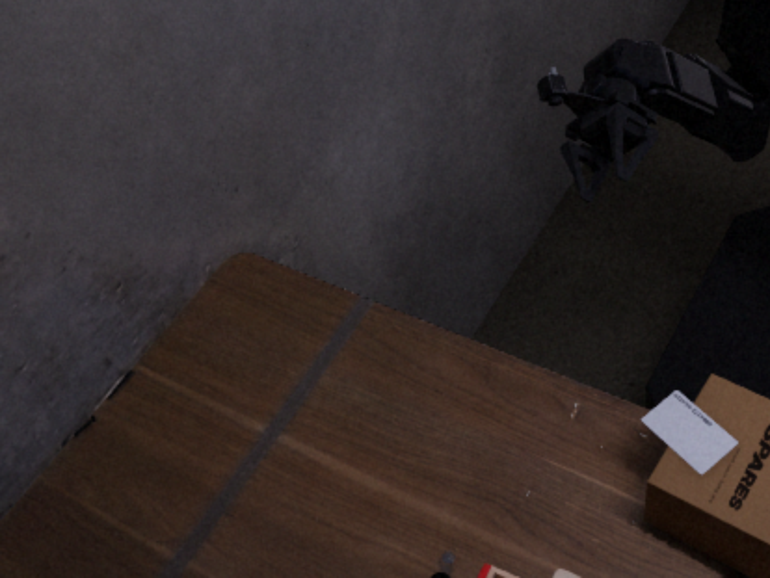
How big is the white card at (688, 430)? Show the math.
Actual size: about 8.6 cm
Opposite edges: (658, 403), (719, 458)
Size in pixels = sqrt((719 - 658)^2 + (458 - 403)^2) = 82 px
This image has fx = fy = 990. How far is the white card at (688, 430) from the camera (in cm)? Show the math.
Depth = focal length * actual size / size in pixels = 990 * 8.6 / 82 = 103.8 cm
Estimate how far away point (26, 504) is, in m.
1.16
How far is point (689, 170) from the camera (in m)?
2.59
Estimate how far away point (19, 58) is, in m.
1.00
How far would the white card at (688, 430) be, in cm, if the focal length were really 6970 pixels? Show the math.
Depth = focal length * actual size / size in pixels = 6970 * 8.6 / 82 = 731.0 cm
